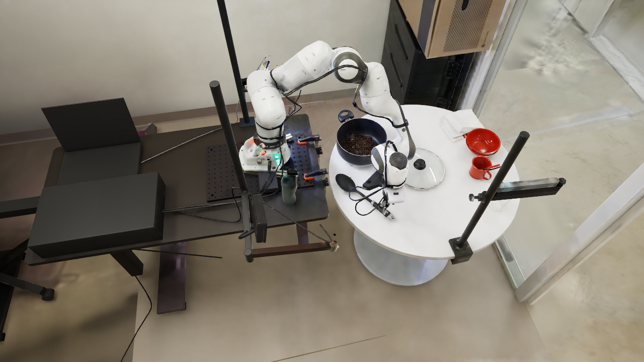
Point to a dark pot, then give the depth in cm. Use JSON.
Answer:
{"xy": [374, 128], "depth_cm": 209.6}

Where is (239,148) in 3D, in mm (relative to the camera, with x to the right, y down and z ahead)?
(-377, -151, 1905)

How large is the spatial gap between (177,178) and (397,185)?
952 millimetres

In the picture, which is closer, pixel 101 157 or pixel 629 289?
pixel 101 157

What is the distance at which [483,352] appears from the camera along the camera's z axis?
2.210 metres

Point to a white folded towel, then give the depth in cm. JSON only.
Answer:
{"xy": [458, 123], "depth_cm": 212.0}

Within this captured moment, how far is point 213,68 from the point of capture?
9.474 ft

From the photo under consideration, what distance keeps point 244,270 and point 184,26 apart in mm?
1563

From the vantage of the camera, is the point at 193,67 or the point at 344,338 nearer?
the point at 344,338

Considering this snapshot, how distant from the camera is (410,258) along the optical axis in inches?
98.63

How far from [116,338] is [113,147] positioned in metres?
1.093

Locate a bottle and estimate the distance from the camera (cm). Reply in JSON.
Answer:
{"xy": [289, 191], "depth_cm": 165.3}

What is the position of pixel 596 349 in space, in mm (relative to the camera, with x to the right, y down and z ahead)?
(1466, 898, 2214)

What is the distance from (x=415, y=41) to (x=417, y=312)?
1.511 meters

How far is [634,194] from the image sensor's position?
1.483 meters

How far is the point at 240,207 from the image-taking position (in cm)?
173.3

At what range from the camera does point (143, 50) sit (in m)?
2.680

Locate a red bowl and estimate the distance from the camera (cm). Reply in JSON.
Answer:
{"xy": [480, 138], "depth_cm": 208.9}

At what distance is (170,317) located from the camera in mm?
2336

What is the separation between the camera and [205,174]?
6.025ft

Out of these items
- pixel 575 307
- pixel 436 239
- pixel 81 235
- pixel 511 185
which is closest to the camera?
pixel 511 185
